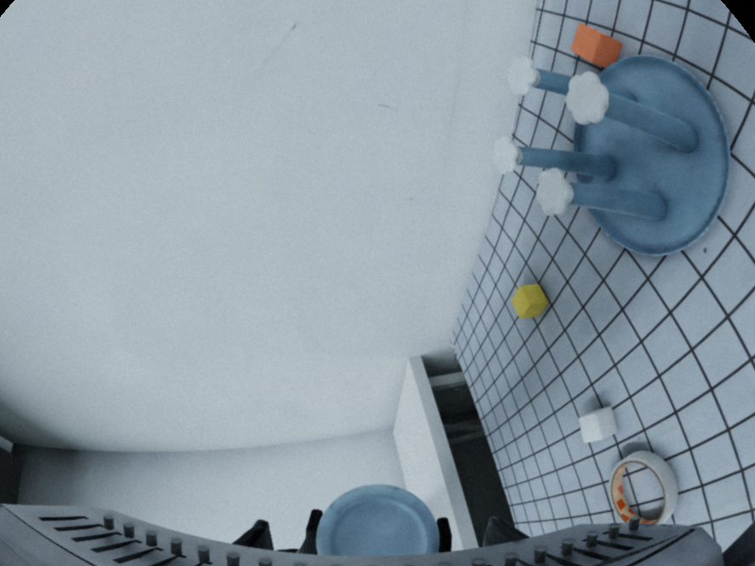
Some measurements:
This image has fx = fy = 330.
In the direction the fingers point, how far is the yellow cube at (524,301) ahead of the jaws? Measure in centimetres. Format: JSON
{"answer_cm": 27}
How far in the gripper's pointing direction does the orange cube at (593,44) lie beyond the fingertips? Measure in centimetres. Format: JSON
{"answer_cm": 4}
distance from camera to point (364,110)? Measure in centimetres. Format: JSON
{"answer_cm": 34}
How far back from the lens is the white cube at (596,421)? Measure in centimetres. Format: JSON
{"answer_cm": 27}
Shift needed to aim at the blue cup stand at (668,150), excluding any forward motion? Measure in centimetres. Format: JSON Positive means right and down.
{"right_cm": 24, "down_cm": -24}
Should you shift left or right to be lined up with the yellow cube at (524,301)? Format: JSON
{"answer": "right"}
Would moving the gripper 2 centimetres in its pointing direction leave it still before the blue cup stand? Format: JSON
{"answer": true}
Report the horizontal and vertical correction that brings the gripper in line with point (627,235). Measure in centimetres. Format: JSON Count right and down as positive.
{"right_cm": 24, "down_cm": -18}
